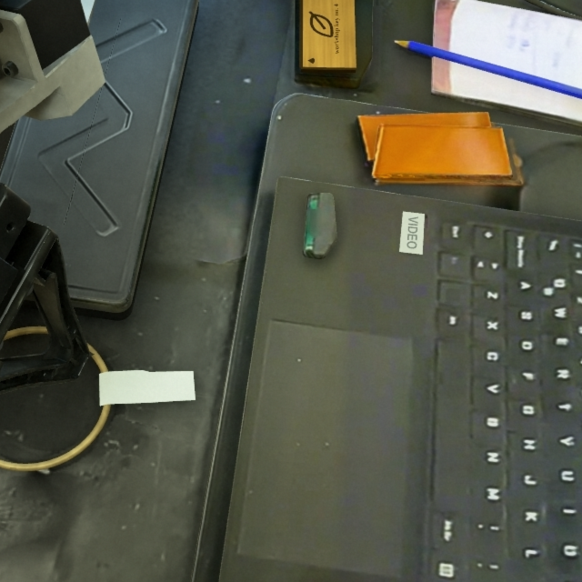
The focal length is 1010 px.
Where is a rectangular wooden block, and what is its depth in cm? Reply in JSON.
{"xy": [331, 55], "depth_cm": 65.7}
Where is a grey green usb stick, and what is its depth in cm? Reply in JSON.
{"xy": [316, 242], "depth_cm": 54.7}
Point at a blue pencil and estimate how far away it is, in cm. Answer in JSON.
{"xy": [420, 46], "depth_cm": 67.4}
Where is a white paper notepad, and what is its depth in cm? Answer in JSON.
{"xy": [525, 42], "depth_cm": 68.9}
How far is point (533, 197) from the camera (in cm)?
59.9
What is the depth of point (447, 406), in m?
0.514
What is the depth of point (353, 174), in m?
0.599
